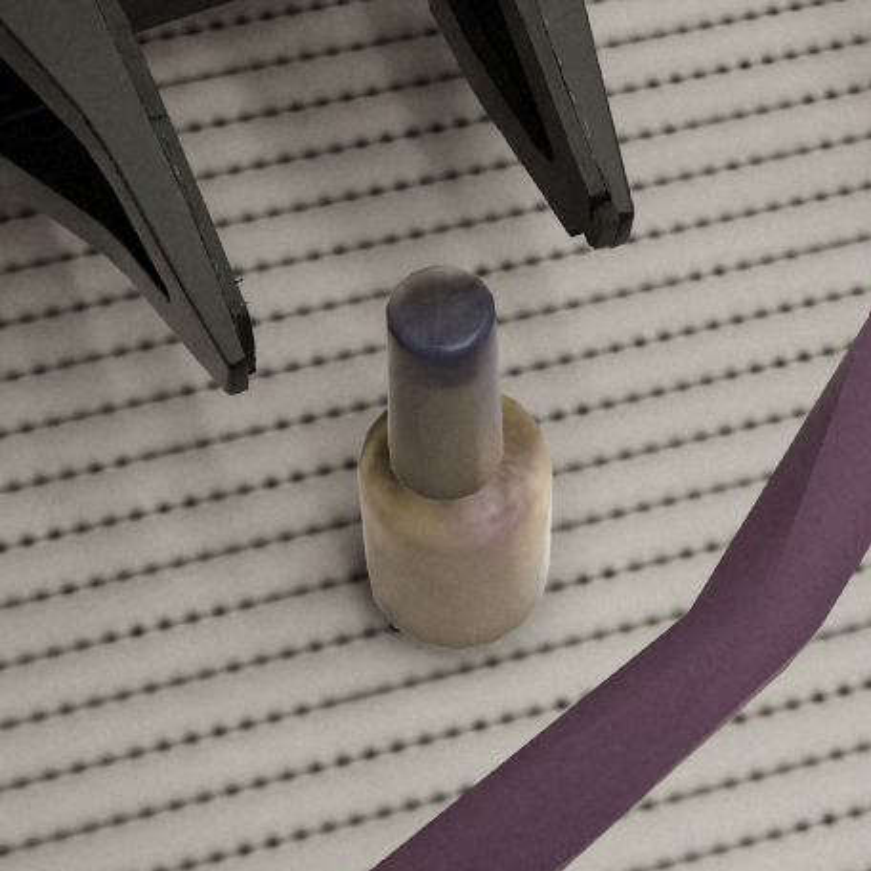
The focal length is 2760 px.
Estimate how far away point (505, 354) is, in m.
0.432
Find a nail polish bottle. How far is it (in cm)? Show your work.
Position in the image: (499, 549)
Endpoints: (363, 533), (551, 513)
Apparent span = √((551 − 363)² + (533 − 513)²) = 189 px
Actual span ≈ 2.7 cm
Distance from the camera = focal length × actual span ÷ apparent span = 2760 × 2.7 ÷ 189 = 39.4 cm
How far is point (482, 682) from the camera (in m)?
0.406
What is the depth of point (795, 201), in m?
0.450
